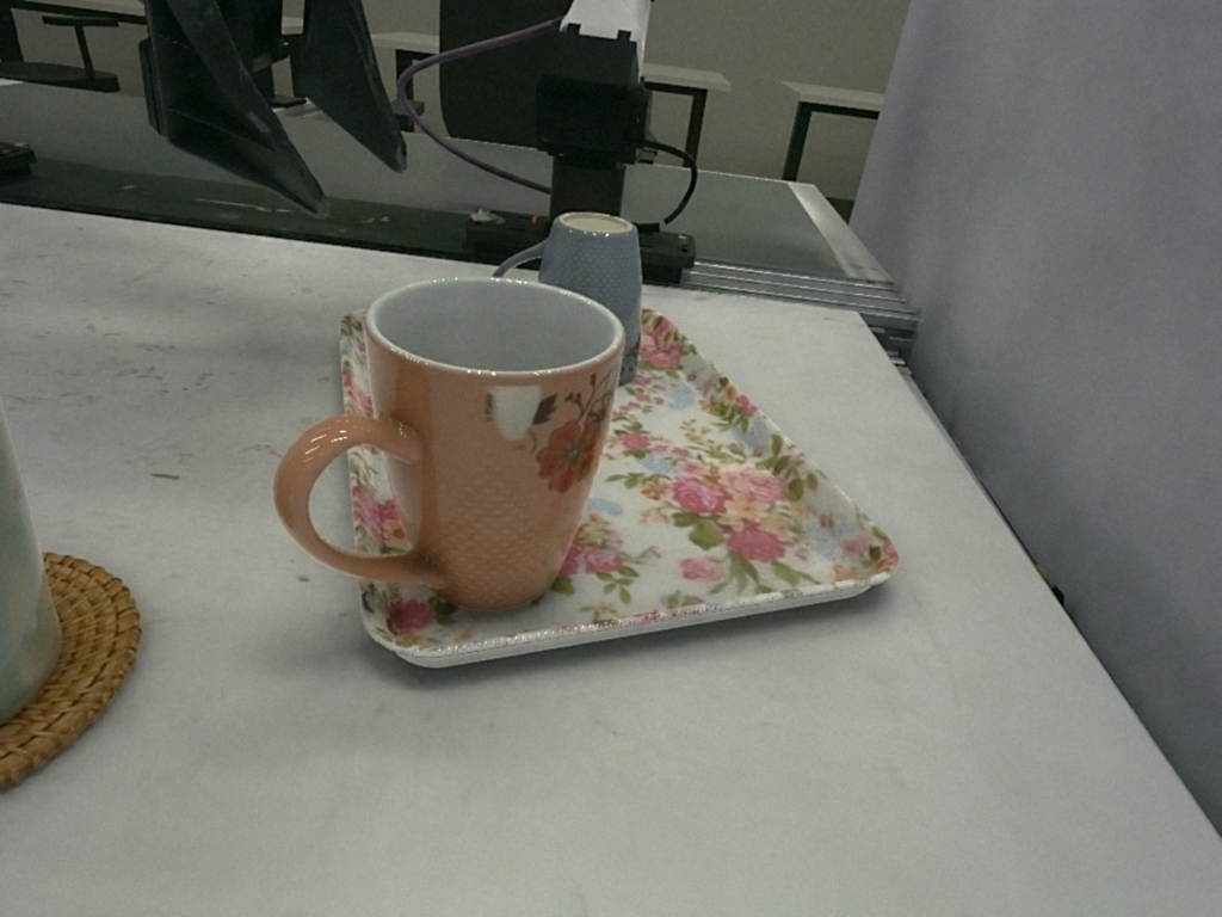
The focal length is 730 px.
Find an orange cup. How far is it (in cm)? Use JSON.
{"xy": [525, 462], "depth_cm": 22.0}
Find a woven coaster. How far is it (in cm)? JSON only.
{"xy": [41, 725], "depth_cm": 20.7}
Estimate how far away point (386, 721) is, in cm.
22.8
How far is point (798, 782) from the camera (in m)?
0.226
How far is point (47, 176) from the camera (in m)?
0.685
